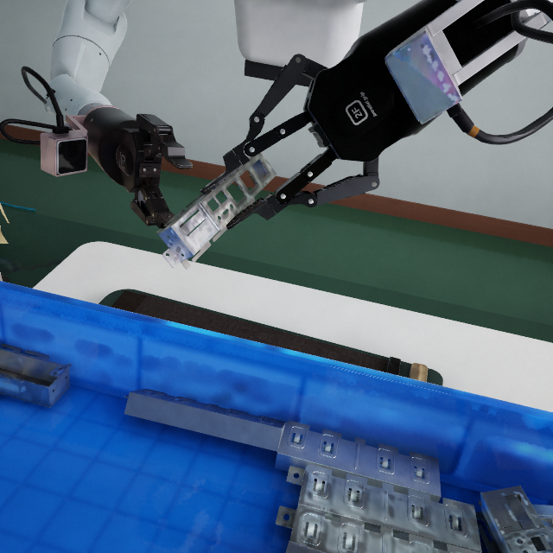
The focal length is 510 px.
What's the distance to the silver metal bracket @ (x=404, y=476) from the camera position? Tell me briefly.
Maybe 34.7 cm.

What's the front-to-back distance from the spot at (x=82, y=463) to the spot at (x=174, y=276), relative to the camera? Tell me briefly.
Around 71.3 cm, I think.

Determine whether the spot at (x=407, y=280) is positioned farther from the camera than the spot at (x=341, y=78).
Yep.

